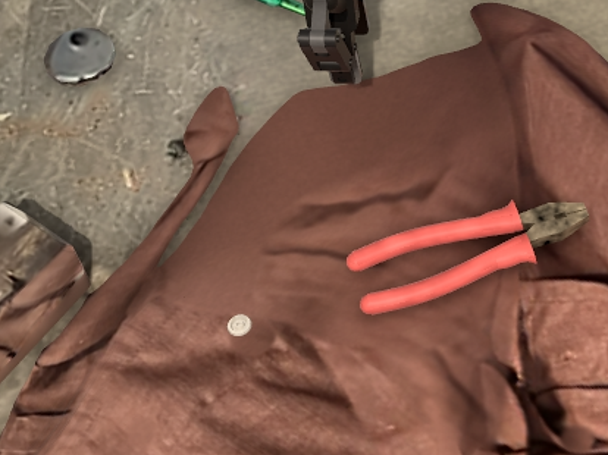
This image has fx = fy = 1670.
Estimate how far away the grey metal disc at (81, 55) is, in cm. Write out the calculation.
Physical size ~ 5.7 cm
Edges: (45, 68), (114, 45)
Size in the image = sqrt((114 - 45)**2 + (68 - 45)**2) = 73 px
Depth = focal length * physical size / size in the image = 1670 * 5.7 / 73 = 130.4 cm
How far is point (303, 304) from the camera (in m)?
1.126
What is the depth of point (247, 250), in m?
1.172
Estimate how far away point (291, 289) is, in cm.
113.5
